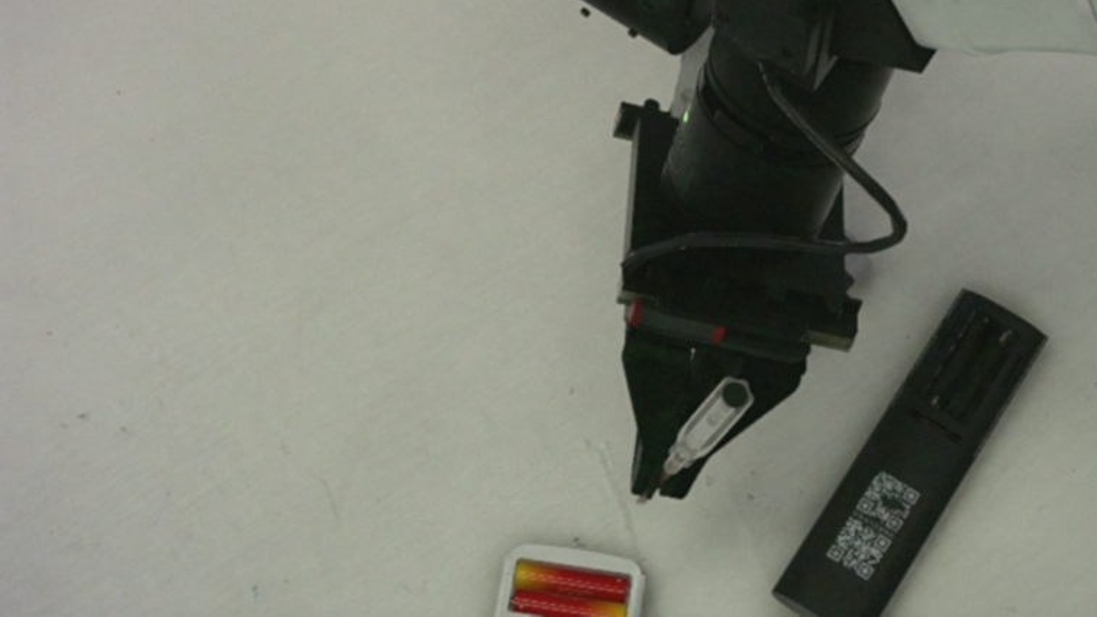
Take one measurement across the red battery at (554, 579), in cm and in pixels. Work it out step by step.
Actual size: about 4.4 cm
Opposite edges: (514, 574), (630, 591)
Size in the image = sqrt((630 - 514)^2 + (591 - 574)^2) = 117 px
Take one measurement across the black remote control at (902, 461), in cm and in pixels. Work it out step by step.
Actual size: about 4.1 cm
Opposite edges: (866, 439), (954, 494)
Size in the image = sqrt((954 - 866)^2 + (494 - 439)^2) = 104 px
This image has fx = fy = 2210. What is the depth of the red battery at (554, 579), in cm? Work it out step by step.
Distance = focal length * actual size / size in the image = 2210 * 4.4 / 117 = 83.1 cm
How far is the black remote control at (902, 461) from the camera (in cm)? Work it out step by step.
Distance = focal length * actual size / size in the image = 2210 * 4.1 / 104 = 87.1 cm
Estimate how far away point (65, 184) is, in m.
0.919
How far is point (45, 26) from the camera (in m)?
0.950
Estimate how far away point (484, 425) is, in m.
0.881
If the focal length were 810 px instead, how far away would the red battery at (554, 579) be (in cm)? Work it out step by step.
Distance = focal length * actual size / size in the image = 810 * 4.4 / 117 = 30.5 cm
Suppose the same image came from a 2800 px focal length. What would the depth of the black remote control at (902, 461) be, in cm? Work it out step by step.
Distance = focal length * actual size / size in the image = 2800 * 4.1 / 104 = 110.4 cm
